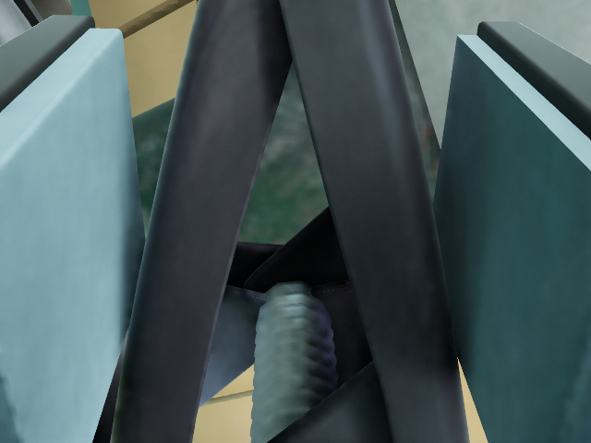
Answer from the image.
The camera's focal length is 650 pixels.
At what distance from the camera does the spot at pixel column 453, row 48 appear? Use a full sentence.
By my estimate, the spot at pixel column 453, row 48 is 8.2 inches from the camera.
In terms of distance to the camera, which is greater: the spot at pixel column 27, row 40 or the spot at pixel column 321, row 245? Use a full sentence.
Measured from the camera, the farther of the spot at pixel column 27, row 40 and the spot at pixel column 321, row 245 is the spot at pixel column 321, row 245.
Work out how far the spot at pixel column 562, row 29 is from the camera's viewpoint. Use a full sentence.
From the lens, the spot at pixel column 562, row 29 is about 7.6 inches away.
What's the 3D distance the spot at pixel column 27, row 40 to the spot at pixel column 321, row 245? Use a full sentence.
The spot at pixel column 321, row 245 lies at a distance from the spot at pixel column 27, row 40 of about 2.6 inches.
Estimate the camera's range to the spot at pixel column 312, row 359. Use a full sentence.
The image puts the spot at pixel column 312, row 359 at a depth of 3.9 inches.
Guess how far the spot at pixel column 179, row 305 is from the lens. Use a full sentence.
Looking through the camera, the spot at pixel column 179, row 305 is about 2.4 inches away.
